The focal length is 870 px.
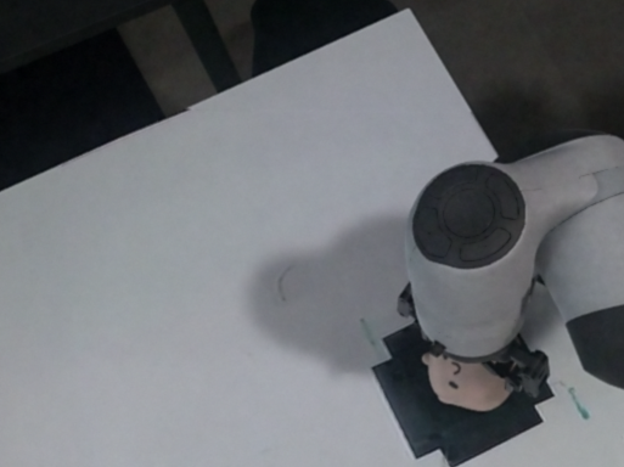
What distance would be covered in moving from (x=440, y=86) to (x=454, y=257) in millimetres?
544

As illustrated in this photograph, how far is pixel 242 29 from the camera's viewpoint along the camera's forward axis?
80.21 inches

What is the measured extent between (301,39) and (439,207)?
135.3 cm

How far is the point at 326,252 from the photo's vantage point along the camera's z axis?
970 millimetres

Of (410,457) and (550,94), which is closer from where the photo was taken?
(410,457)

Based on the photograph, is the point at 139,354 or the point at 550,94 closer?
the point at 139,354

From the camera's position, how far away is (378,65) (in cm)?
105.4

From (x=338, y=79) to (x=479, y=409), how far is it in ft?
1.445

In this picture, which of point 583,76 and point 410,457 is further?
point 583,76

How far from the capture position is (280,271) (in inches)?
38.23

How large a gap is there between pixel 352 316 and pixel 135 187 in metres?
0.312

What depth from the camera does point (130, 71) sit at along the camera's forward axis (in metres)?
2.043

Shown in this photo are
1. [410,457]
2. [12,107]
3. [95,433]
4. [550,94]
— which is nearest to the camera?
[410,457]

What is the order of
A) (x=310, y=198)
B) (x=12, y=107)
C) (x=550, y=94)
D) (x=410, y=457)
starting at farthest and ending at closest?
1. (x=12, y=107)
2. (x=550, y=94)
3. (x=310, y=198)
4. (x=410, y=457)

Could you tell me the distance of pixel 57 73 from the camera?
2077 millimetres

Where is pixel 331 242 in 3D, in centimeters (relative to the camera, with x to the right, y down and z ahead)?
(2.2, 1.0, 97.4)

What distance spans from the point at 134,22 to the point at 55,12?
94.4 centimetres

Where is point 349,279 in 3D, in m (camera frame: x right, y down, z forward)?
(0.042, 0.050, 0.953)

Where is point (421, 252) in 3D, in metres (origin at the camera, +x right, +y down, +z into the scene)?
(0.068, 0.012, 0.538)

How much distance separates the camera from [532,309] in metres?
0.902

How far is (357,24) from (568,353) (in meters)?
1.021

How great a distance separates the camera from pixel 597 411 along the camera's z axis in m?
0.850

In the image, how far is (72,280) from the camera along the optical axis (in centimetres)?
101.4
